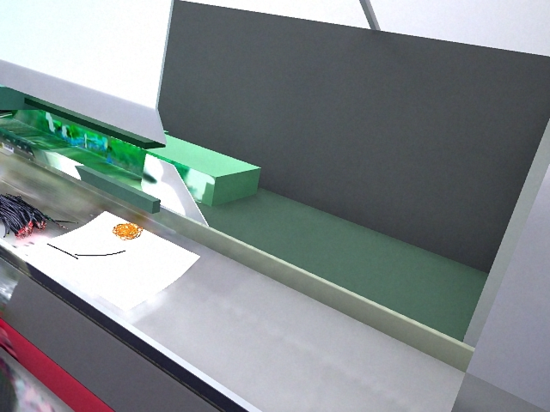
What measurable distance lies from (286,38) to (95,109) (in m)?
0.715

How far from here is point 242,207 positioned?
1.159 meters

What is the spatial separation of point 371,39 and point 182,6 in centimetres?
63.7

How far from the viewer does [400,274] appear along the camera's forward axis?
95.0cm

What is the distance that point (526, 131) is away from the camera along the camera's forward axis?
3.107ft

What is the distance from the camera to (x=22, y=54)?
68.2cm

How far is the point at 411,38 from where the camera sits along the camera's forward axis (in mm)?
1035

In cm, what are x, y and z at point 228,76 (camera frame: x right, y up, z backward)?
(-14.1, 39.0, -133.4)

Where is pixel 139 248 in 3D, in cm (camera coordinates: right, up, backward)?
(-29.0, -9.1, -94.6)

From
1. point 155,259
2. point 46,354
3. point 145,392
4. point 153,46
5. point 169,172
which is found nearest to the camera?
point 153,46

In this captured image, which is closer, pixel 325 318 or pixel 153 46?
pixel 153 46

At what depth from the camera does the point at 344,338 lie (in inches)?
29.74

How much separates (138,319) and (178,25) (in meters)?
1.011

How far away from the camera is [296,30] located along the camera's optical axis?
1.187 m

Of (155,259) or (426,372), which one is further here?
(155,259)

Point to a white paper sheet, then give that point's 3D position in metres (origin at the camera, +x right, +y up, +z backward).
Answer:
(140,263), at (-0.275, -0.117, -0.904)

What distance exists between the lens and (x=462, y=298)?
0.897 m

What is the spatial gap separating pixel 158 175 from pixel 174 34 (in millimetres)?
611
